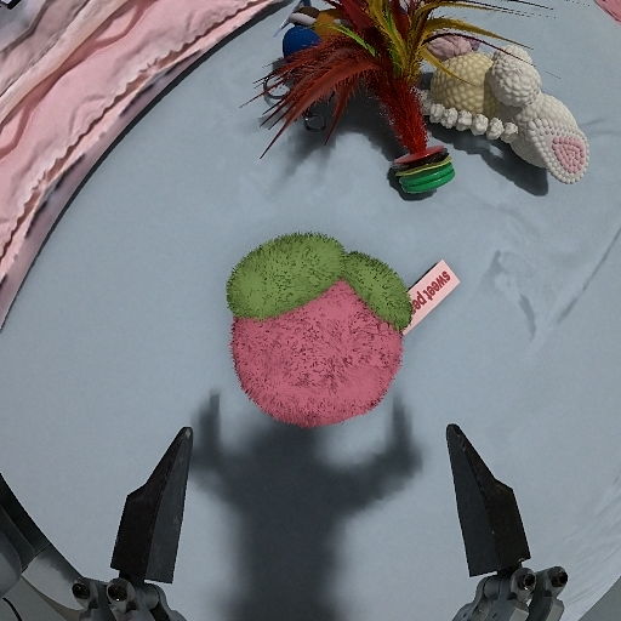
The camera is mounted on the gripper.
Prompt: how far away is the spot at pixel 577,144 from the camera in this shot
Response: 118 mm

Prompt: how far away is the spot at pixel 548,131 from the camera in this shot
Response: 115 mm

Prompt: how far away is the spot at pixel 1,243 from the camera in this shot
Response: 144 mm

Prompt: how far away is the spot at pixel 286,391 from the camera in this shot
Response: 139 mm

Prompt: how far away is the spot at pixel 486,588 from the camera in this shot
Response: 56 mm

